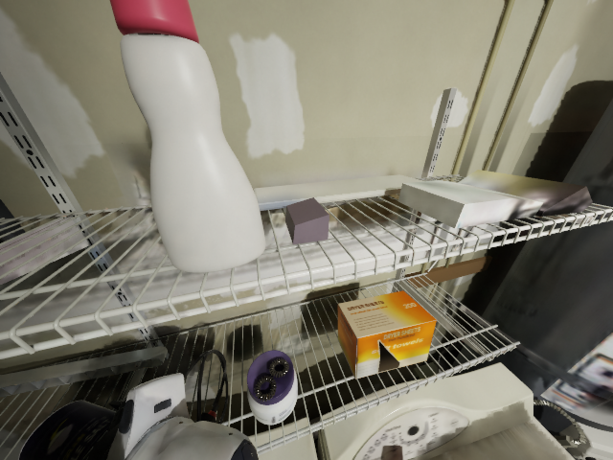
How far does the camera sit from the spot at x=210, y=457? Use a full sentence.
From the lens, the spot at x=210, y=457 is about 18.2 cm away.
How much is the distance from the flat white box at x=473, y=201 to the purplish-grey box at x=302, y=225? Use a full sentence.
The direct distance between the flat white box at x=473, y=201 and the purplish-grey box at x=302, y=225 works out to 23.2 cm.
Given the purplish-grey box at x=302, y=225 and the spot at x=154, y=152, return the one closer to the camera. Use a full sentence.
Looking at the purplish-grey box at x=302, y=225 and the spot at x=154, y=152, what sits nearer the lens is the spot at x=154, y=152.
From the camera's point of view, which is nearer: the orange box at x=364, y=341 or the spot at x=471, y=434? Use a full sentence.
Between the orange box at x=364, y=341 and the spot at x=471, y=434, the one more in the foreground is the orange box at x=364, y=341.
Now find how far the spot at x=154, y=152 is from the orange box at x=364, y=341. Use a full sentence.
The segment joining the orange box at x=364, y=341 and the spot at x=154, y=152 has a length of 43.8 cm.
